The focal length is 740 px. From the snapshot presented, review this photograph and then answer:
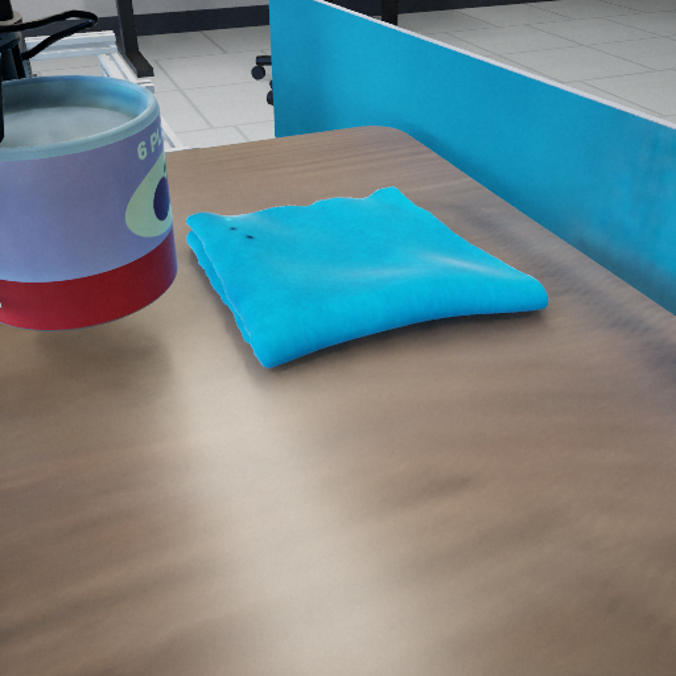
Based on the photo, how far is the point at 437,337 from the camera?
0.878 ft

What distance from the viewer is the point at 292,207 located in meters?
0.331

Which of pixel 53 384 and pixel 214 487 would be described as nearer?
pixel 214 487

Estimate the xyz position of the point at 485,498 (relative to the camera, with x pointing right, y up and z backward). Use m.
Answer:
(0.040, -0.044, -0.203)

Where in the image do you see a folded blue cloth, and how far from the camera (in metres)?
[362,276], 0.274 metres

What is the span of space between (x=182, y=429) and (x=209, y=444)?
0.036 ft

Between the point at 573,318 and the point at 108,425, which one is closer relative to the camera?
the point at 108,425

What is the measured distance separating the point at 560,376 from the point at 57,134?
0.176 m

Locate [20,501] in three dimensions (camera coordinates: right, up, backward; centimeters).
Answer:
(-8.6, -4.4, -20.2)

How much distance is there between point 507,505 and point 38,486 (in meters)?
0.129

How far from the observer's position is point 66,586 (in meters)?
0.179

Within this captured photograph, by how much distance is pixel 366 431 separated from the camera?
0.741 ft

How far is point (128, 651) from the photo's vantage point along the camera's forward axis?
6.50 inches

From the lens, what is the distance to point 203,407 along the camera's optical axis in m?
0.235

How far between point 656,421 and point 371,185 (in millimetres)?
201

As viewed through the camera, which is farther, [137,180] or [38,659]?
[137,180]

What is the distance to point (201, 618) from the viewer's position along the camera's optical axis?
0.172 metres

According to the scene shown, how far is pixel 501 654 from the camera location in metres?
0.165
